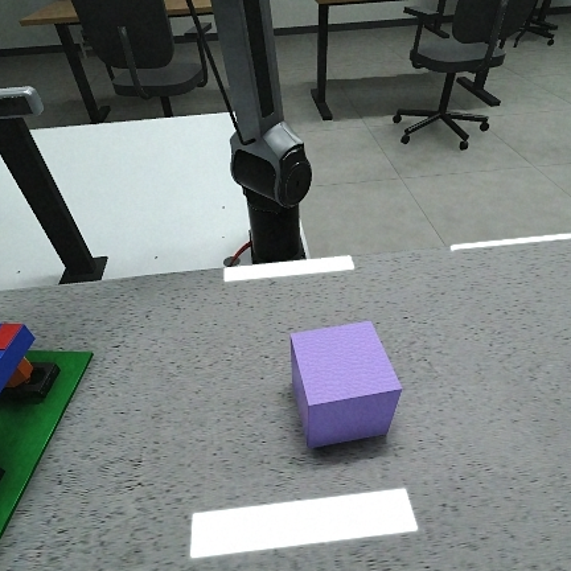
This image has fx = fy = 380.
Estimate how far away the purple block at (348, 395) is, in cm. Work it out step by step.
Actual size ≈ 8.0 cm
Edge pixels: (335, 326), (357, 438)
Apparent size = sqrt((357 - 335)^2 + (438 - 326)^2) = 114 px
Depth = focal length * actual size / apparent size = 380 * 8.0 / 114 = 26.7 cm
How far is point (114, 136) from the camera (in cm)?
94.4
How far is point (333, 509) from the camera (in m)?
0.244
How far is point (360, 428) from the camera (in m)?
0.264
